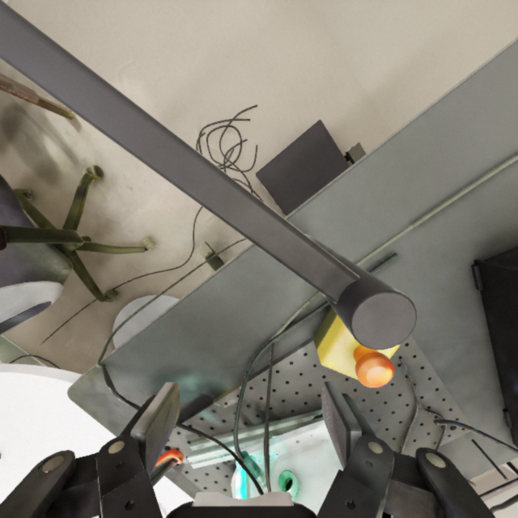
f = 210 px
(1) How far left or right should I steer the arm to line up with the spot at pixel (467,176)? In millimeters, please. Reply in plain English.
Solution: Measured sideways from the fingers, the position of the spot at pixel (467,176) is 262 mm right.
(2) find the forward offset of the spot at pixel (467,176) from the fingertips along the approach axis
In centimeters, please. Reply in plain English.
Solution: For the fingertips to be even with the spot at pixel (467,176), the arm must advance 12.7 cm.
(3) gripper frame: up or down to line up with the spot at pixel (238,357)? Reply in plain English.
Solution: To aim directly at the spot at pixel (238,357), the end effector must shift, in its own frame, down.
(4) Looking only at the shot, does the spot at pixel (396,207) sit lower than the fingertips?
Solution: No.
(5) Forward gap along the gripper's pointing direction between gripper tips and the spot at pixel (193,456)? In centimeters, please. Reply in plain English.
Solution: The approach depth from the fingertips to the spot at pixel (193,456) is about 18.8 cm.
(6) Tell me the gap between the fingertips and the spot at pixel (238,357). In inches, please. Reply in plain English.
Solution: From the fingertips, the distance to the spot at pixel (238,357) comes to 7.9 in.
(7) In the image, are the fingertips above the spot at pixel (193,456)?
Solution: Yes.
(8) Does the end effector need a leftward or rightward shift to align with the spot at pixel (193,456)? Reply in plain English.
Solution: To bring the tool in line with the spot at pixel (193,456), nudge it left.
